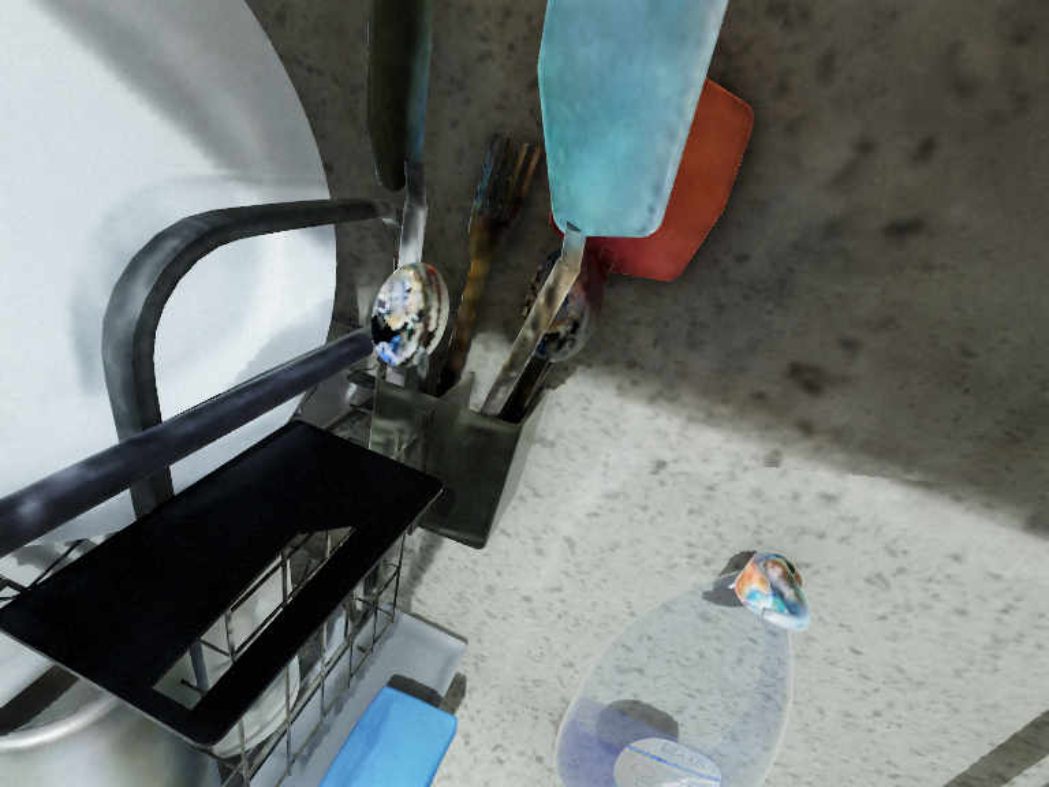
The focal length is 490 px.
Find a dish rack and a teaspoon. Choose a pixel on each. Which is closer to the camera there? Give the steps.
Dish rack: at (182, 575), depth ≈ 15.0 cm
Teaspoon: at (407, 301), depth ≈ 22.5 cm
Comparison: 15.0 < 22.5
Closer to the camera: dish rack
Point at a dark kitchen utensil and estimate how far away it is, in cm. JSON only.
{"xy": [387, 107], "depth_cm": 19.8}
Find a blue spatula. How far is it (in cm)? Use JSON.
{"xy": [615, 164], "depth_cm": 14.8}
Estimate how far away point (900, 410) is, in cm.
24.6
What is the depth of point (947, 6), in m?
0.183
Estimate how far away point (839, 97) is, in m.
0.204
